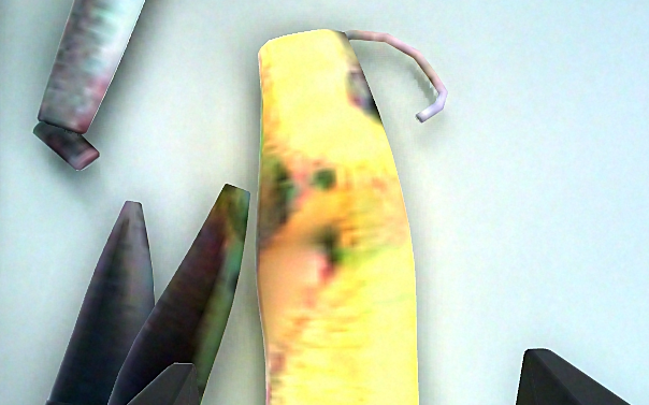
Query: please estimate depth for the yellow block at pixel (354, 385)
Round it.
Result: It's about 11 cm away.
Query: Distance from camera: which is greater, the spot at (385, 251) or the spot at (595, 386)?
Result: the spot at (385, 251)
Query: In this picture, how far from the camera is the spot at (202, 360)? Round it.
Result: Roughly 10 cm from the viewpoint.
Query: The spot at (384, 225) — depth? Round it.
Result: 11 cm or so.
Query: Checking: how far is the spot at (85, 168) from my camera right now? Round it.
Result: Approximately 12 cm.
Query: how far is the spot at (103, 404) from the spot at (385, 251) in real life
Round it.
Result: approx 5 cm
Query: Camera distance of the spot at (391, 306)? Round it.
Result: That's 11 cm.
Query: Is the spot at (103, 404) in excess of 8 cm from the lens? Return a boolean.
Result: true
